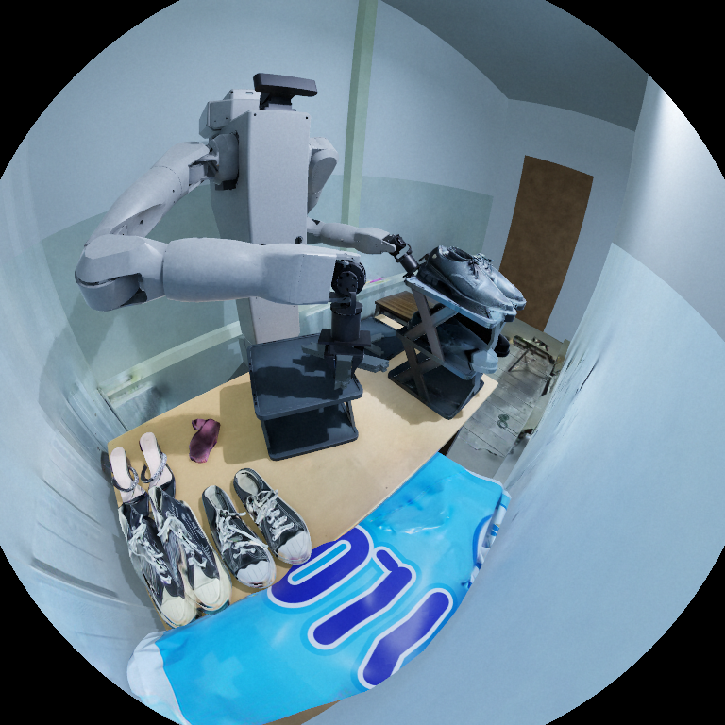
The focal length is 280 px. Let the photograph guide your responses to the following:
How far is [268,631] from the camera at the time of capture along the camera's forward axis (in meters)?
0.28

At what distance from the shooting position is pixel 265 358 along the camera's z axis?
0.69 metres

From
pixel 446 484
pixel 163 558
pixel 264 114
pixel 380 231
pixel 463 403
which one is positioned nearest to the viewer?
pixel 163 558

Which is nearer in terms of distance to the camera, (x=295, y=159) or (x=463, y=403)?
(x=295, y=159)

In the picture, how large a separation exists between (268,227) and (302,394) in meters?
0.45

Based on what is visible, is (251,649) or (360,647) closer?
(251,649)

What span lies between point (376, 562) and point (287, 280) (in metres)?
0.56

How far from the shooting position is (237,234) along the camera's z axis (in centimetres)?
70.1

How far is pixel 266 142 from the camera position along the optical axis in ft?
1.68

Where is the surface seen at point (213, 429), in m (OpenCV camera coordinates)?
(-0.410, 0.186, 0.682)

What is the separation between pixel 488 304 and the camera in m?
0.60

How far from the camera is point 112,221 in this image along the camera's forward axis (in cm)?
30.1

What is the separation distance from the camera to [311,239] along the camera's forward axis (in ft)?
3.68

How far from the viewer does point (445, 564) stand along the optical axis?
1.541 ft

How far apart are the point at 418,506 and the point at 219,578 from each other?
20.26 inches

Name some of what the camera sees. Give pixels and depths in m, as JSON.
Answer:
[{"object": "black high top sneaker", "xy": [205, 580], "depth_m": 0.365}, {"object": "tall black shoe rack", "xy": [446, 395], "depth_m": 0.875}, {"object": "leather shoe", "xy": [450, 267], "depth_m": 0.649}, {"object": "blue plastic sheet", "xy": [442, 516], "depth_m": 0.604}, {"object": "black low-top sneaker", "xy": [293, 543], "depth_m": 0.462}]

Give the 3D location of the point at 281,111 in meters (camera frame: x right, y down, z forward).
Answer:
(-0.203, -0.632, 0.484)

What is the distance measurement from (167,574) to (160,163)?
855 millimetres
